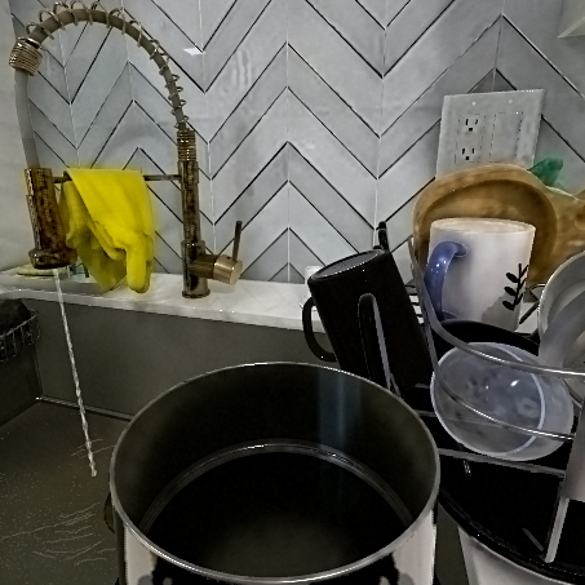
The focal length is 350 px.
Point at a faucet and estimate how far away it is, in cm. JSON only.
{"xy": [194, 283], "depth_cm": 58.3}
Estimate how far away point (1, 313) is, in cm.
58.9
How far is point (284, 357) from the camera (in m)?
0.524
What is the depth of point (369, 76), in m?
0.531
